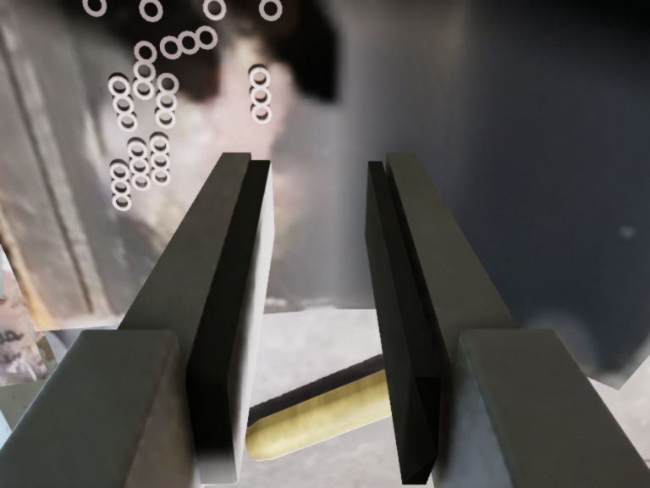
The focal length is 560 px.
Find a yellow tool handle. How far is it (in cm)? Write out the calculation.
Location: (310, 427)
Opposite edges: (311, 398), (327, 438)
Apparent span = √((327 - 311)² + (438 - 398)²) = 43 px
Real span ≈ 1.2 cm
Depth = focal length × real span / apparent span = 560 × 1.2 / 43 = 15.6 cm
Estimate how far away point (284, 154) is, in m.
0.114
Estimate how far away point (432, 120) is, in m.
0.107
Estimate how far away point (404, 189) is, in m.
0.069
